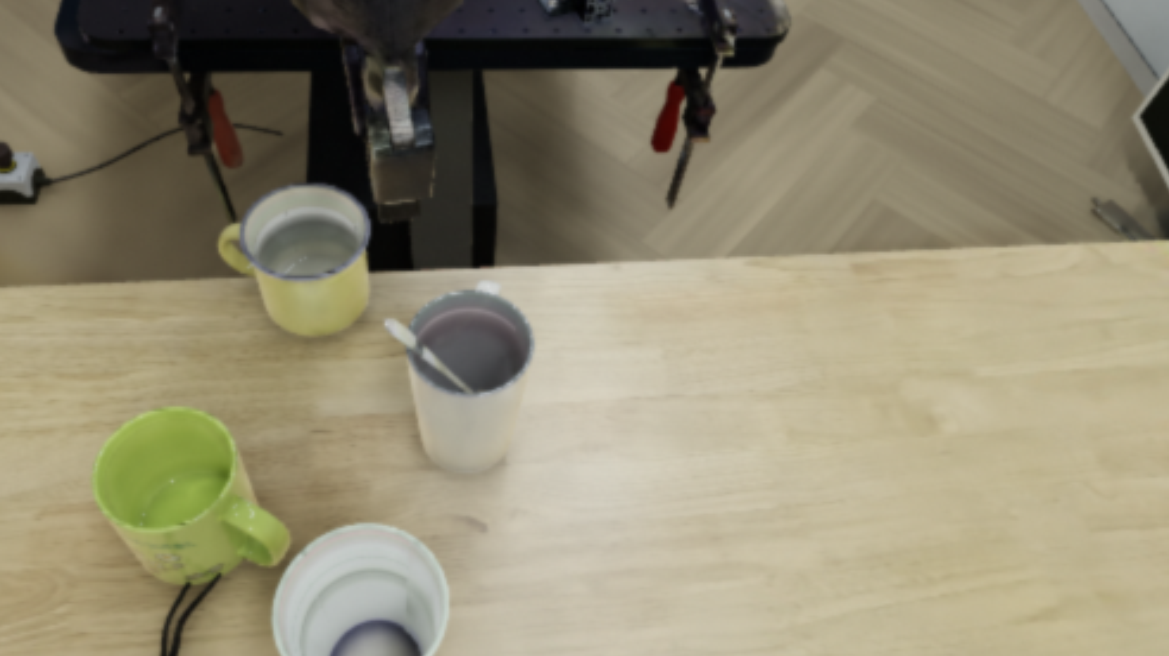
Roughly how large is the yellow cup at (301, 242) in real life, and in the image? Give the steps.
True size ≈ 12.0 cm
Edges: (263, 195), (360, 316)
Apparent size = √((360 - 263)² + (316 - 195)²) = 155 px
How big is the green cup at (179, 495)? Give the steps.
True size ≈ 12.2 cm
Edges: (134, 418), (225, 574)
Apparent size = √((225 - 134)² + (574 - 418)²) = 181 px
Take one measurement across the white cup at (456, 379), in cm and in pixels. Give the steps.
True size ≈ 7.8 cm
Edges: (411, 387), (529, 368)
Apparent size = √((529 - 411)² + (387 - 368)²) = 120 px
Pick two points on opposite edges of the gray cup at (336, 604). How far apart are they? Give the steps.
True size ≈ 9.1 cm
Edges: (283, 577), (434, 653)
Apparent size = √((434 - 283)² + (653 - 577)²) = 169 px
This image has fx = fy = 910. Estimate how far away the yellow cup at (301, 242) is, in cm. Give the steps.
Depth = focal length × true size / apparent size = 910 × 12.0 / 155 = 70.5 cm
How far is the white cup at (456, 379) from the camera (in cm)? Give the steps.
Depth = focal length × true size / apparent size = 910 × 7.8 / 120 = 59.1 cm
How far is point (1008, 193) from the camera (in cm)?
189.2
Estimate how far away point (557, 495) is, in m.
0.68
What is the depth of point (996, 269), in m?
0.85
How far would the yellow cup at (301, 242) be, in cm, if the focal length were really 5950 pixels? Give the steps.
Depth = focal length × true size / apparent size = 5950 × 12.0 / 155 = 460.6 cm
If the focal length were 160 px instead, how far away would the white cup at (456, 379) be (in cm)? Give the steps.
Depth = focal length × true size / apparent size = 160 × 7.8 / 120 = 10.4 cm
